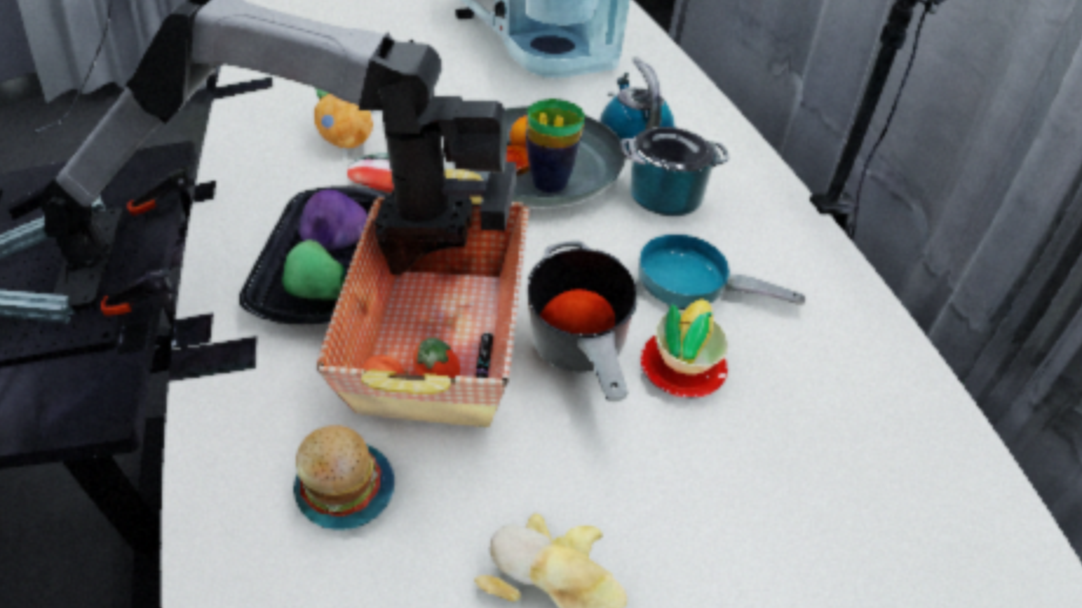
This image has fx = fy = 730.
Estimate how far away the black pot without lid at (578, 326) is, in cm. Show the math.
Real size ≈ 13.7 cm
Edge pixels: (574, 373), (587, 246)
Size in pixels = √((587 − 574)² + (373 − 246)²) = 128 px
Distance from the camera = focal length × real size / size in pixels = 730 × 13.7 / 128 = 78.1 cm
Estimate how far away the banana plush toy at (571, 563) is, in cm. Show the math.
Real size ≈ 11.7 cm
Edge pixels: (511, 523), (626, 601)
Size in pixels = √((626 − 511)² + (601 − 523)²) = 139 px
Distance from the camera = focal length × real size / size in pixels = 730 × 11.7 / 139 = 61.4 cm
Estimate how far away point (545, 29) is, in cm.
130.4
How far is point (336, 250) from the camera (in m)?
0.882
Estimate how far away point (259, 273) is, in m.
0.813
